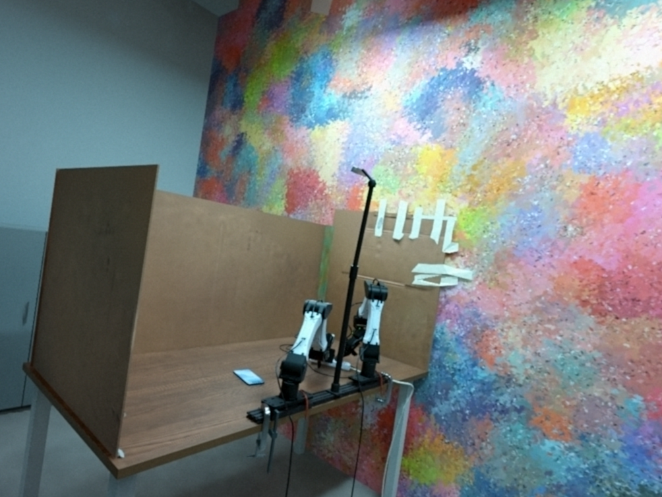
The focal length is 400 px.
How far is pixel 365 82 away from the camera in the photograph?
2659 mm

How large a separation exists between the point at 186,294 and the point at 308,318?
0.714 m

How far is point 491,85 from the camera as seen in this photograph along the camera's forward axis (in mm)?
2120

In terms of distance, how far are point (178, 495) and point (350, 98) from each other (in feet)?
8.360

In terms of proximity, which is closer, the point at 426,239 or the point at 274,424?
the point at 274,424

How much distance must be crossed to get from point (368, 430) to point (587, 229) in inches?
63.48

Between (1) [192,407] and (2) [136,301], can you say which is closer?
(2) [136,301]

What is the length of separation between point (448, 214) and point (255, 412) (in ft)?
4.773

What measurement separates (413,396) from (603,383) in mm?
912

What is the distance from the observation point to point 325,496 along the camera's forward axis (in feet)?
7.299

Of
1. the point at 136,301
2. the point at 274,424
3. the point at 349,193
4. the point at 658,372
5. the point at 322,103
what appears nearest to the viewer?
the point at 136,301

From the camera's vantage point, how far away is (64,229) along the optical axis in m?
1.376

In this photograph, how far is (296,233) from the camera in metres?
2.451

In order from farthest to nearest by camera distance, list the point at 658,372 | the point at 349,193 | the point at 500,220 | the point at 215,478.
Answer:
the point at 349,193
the point at 215,478
the point at 500,220
the point at 658,372

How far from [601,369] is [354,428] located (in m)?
1.391

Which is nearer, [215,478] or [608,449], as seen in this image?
[608,449]

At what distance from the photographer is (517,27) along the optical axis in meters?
2.063

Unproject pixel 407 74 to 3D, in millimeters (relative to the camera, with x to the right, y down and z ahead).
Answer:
(465, -1063, 2459)

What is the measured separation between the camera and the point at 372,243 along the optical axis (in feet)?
8.157

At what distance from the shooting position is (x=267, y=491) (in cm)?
218.9

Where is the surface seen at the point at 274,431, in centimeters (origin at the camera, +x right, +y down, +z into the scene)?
(-18.1, 58.6, 128.8)

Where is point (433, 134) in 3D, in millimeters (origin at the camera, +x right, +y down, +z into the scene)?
(588, -654, 2309)

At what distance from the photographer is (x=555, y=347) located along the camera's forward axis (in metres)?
1.822
